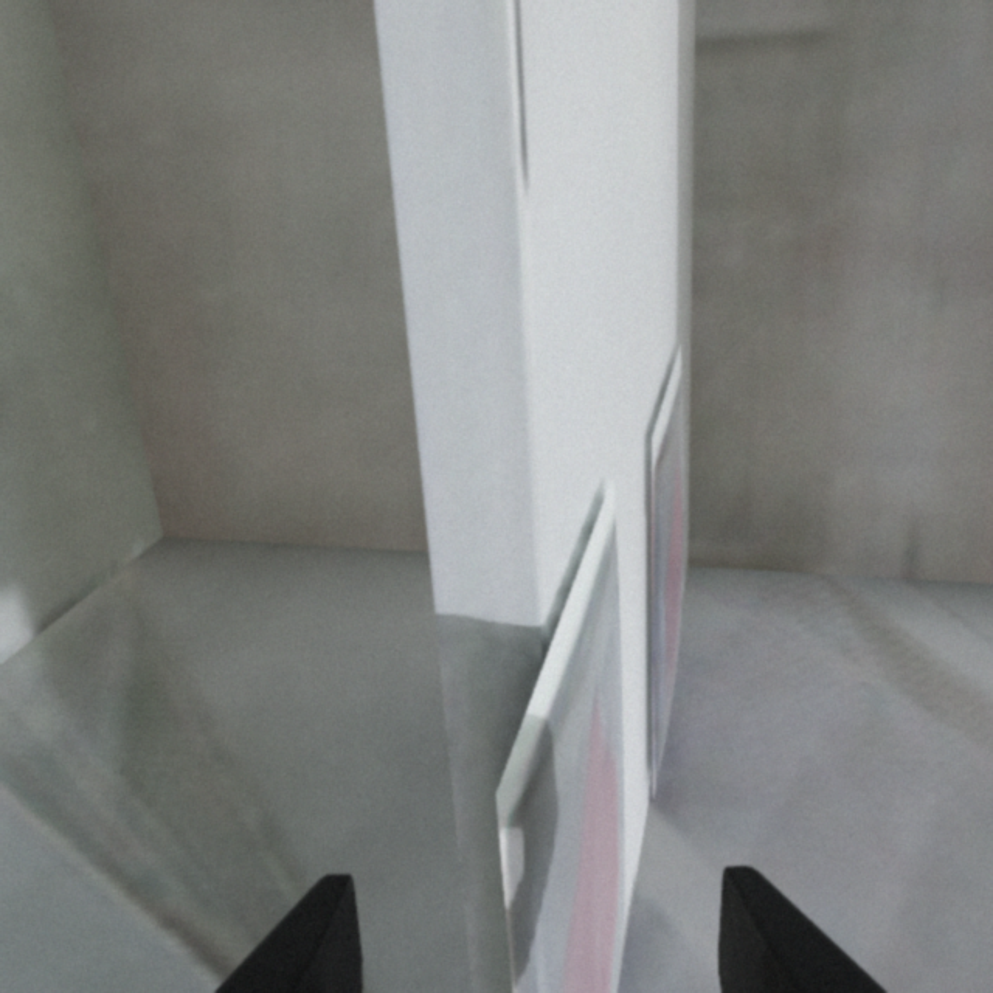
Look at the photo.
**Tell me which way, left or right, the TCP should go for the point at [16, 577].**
Easy: left.

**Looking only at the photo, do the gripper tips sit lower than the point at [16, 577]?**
Yes.

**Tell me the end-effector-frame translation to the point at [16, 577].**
The fingertips will meet the point at [16, 577] after a gripper-frame move of 19.7 cm left, 9.5 cm down and 27.0 cm forward.

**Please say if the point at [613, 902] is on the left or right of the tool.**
Right, as far as I can tell.

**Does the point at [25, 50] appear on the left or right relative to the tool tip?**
The answer is left.

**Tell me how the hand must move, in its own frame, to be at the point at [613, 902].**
Move the gripper 1.6 cm right, 5.4 cm down and 5.9 cm forward.

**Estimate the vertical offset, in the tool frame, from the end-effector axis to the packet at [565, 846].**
Go 1.1 cm down.

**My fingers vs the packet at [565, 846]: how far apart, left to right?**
0.4 cm right, roughly.

